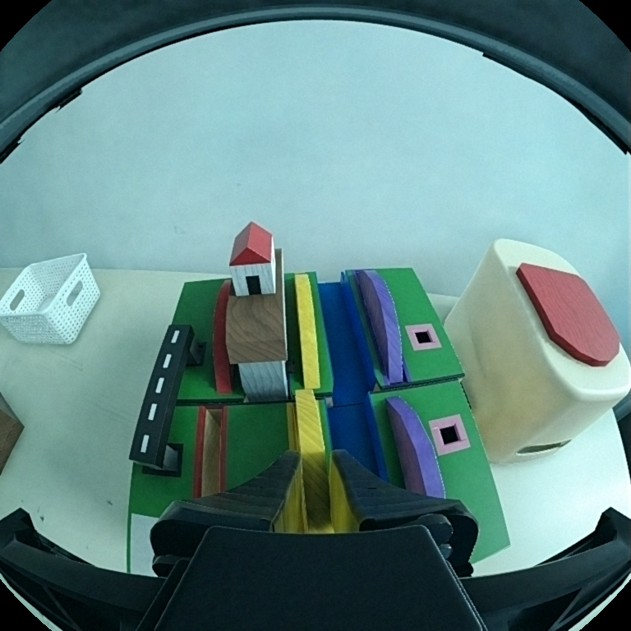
Tell me how far into the scene the straight bridge @ (151, 443) sits, measured from the camera.
a) 6.1 cm b) 12.5 cm c) 4.3 cm d) 8.7 cm
b

Where along the depth axis is point (280, 433), counting from the camera?
a) 5.3 cm b) 7.6 cm c) 11.0 cm d) 15.8 cm
d

Can you tell how far the hut @ (252, 245) is from the camera?
a) 9.1 cm b) 14.9 cm c) 3.4 cm d) 5.5 cm
b

